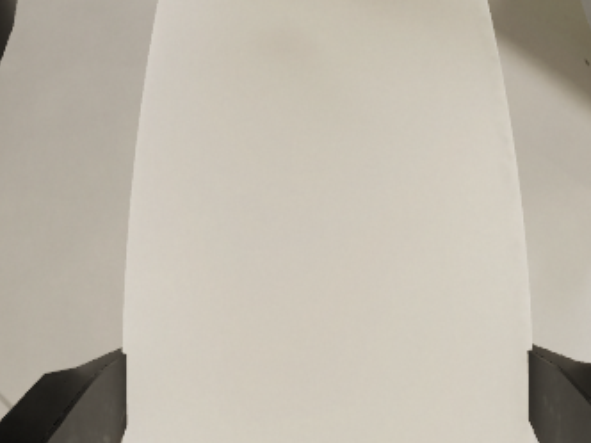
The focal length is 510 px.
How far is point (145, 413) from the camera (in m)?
0.11
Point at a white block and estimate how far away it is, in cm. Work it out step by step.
Location: (360, 378)
Endpoints: (126, 251), (526, 251)
Apparent size = 526 - 126 = 400 px
True size ~ 9.5 cm
Distance = focal length * true size / apparent size = 510 * 9.5 / 400 = 12.1 cm
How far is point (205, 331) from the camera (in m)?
0.11
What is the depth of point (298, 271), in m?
0.12
